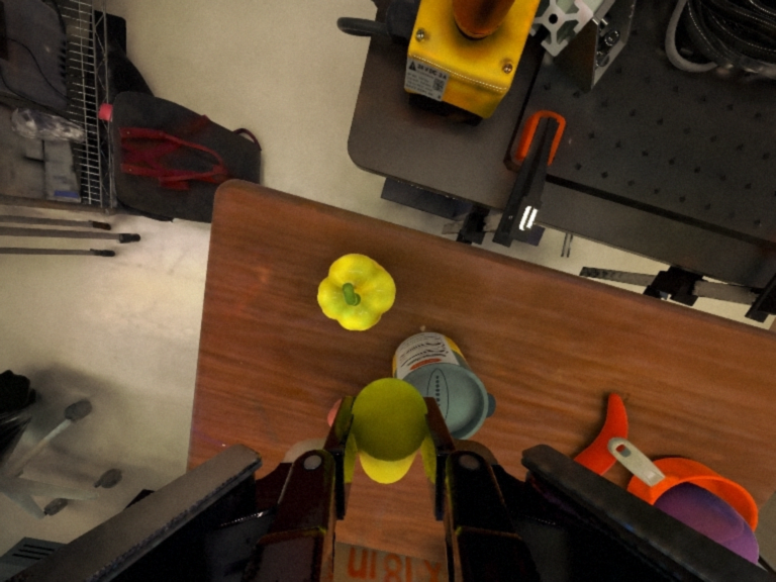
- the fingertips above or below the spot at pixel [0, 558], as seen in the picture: Above.
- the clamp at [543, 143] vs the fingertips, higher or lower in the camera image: Higher.
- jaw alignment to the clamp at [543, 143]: 122 millimeters right, 170 millimeters up.
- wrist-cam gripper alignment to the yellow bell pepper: 19 millimeters left, 52 millimeters up.
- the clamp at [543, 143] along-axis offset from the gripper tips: 87 millimeters.
